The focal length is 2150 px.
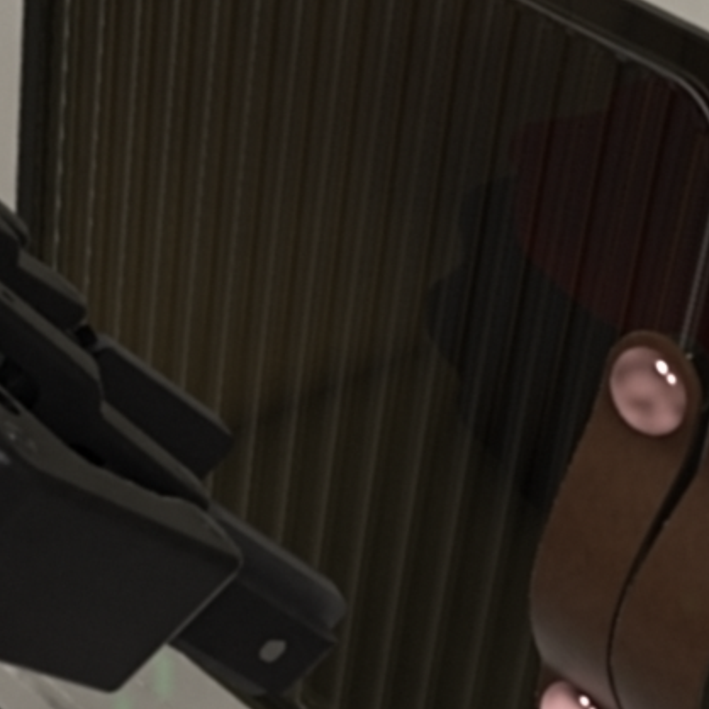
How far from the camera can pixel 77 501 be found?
0.870ft

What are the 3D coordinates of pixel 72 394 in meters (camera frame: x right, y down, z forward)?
(-0.040, 0.006, 0.305)

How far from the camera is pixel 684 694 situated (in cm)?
36.7

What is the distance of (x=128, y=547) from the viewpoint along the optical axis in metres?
0.279

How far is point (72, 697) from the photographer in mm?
554

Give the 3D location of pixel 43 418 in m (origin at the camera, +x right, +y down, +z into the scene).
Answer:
(-0.044, 0.009, 0.305)

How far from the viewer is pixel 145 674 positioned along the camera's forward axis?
0.526 m

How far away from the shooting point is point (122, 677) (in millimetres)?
301

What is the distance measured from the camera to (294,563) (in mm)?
342

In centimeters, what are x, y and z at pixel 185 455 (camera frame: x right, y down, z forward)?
(-3.0, 1.8, 38.4)

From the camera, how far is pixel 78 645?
288 mm

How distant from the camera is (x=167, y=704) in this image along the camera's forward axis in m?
0.523
